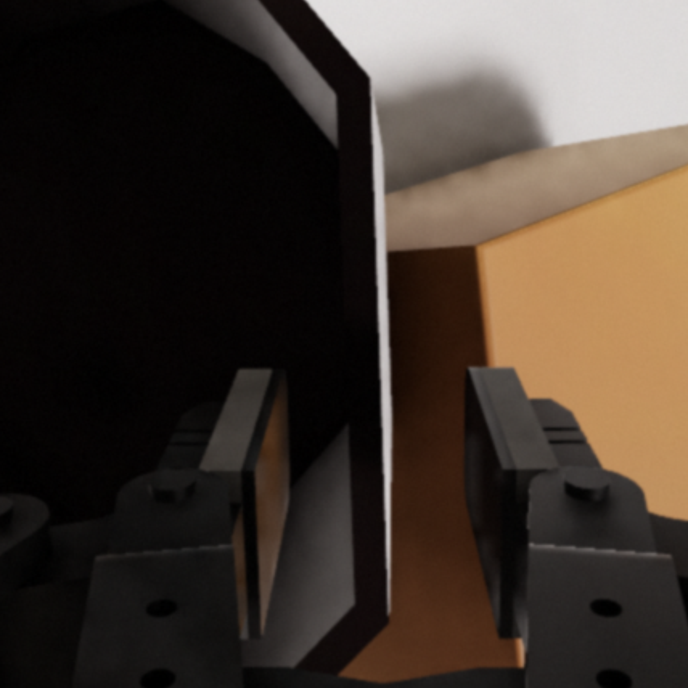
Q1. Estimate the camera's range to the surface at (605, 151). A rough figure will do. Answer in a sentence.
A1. The surface at (605, 151) sits about 14 inches away.

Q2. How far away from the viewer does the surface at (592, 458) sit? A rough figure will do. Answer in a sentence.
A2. The camera is 5 inches from the surface at (592, 458).

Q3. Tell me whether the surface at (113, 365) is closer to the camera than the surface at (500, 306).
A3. no

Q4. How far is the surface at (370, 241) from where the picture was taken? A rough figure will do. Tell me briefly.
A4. Somewhere near 6 inches.

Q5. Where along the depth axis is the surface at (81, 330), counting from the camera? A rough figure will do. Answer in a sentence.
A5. It's 11 inches away.

